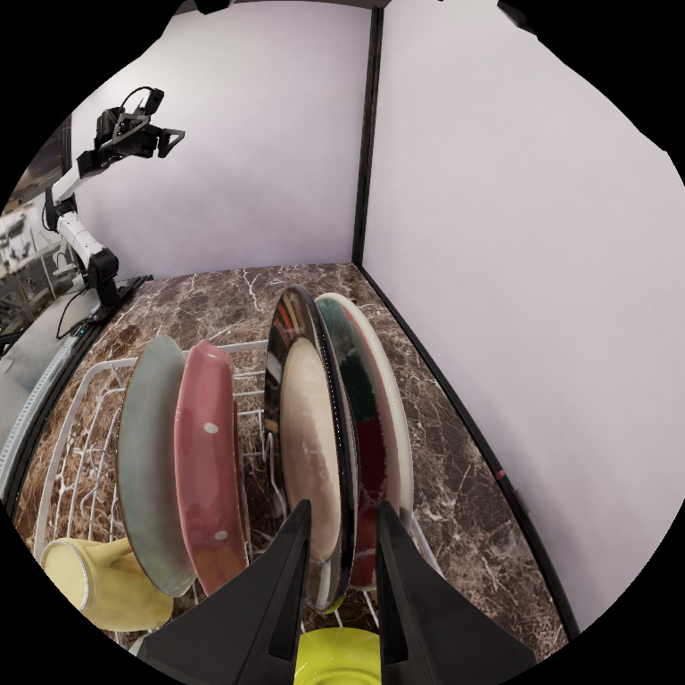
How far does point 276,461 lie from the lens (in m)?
0.240

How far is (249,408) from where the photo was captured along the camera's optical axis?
0.335 metres

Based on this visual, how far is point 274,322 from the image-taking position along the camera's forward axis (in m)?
0.217

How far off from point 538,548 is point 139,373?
0.439 meters

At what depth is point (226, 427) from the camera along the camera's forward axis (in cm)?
10.9

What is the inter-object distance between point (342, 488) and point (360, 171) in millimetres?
815

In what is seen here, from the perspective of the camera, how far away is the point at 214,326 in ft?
1.586

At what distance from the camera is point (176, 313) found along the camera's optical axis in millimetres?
517

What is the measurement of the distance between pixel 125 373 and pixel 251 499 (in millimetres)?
338

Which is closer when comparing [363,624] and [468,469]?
[363,624]

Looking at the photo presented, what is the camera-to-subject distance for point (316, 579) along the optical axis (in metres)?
0.112

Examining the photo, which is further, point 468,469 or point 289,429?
point 468,469

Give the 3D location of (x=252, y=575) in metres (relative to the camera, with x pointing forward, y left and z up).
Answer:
(0.040, 0.021, -0.054)

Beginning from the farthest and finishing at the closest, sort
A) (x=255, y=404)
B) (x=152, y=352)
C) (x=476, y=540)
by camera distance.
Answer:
(x=255, y=404) → (x=476, y=540) → (x=152, y=352)

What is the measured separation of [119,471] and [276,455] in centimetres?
18.4

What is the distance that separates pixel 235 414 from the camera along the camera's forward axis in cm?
15.1

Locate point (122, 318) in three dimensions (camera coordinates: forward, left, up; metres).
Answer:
(0.487, 0.554, 0.060)
